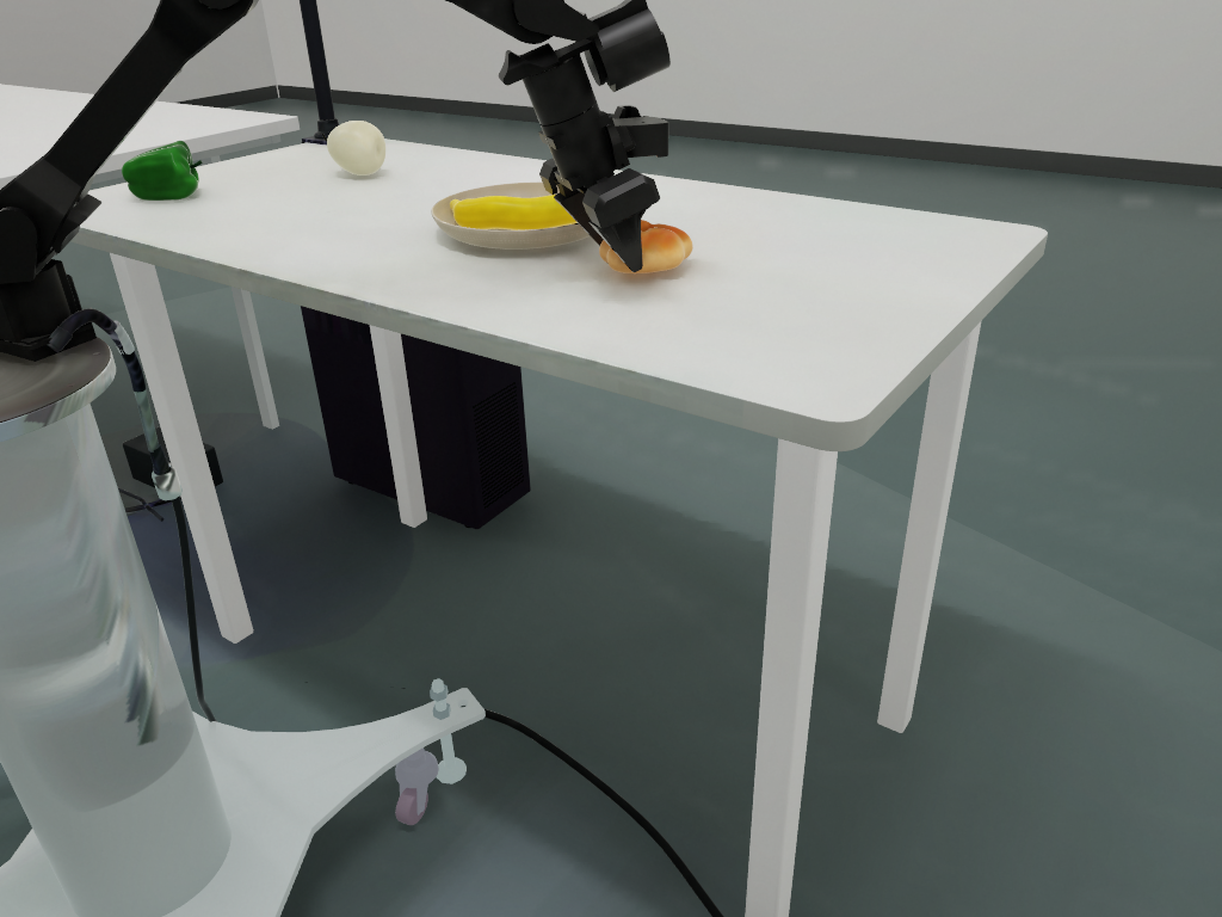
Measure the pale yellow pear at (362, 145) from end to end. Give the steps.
Physical span ≈ 7.8 cm
Edge pixels: (334, 160), (382, 135)
Span in pixels = sqrt((382 - 334)^2 + (160 - 135)^2) = 54 px
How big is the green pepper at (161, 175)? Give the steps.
Physical span ≈ 10.3 cm
Edge pixels: (127, 187), (202, 162)
Span in pixels = sqrt((202 - 127)^2 + (187 - 162)^2) = 79 px
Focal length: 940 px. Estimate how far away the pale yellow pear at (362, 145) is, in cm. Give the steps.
Distance from the camera = focal length * physical span / span in pixels = 940 * 7.8 / 54 = 135.8 cm
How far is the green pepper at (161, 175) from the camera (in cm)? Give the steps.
Distance from the camera = focal length * physical span / span in pixels = 940 * 10.3 / 79 = 122.6 cm
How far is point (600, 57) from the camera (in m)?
0.841
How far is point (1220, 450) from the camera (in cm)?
211.9
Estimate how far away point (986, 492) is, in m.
1.991
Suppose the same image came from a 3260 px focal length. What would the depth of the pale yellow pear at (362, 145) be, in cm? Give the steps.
Distance from the camera = focal length * physical span / span in pixels = 3260 * 7.8 / 54 = 470.9 cm
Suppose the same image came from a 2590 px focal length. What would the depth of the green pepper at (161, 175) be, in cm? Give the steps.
Distance from the camera = focal length * physical span / span in pixels = 2590 * 10.3 / 79 = 337.7 cm
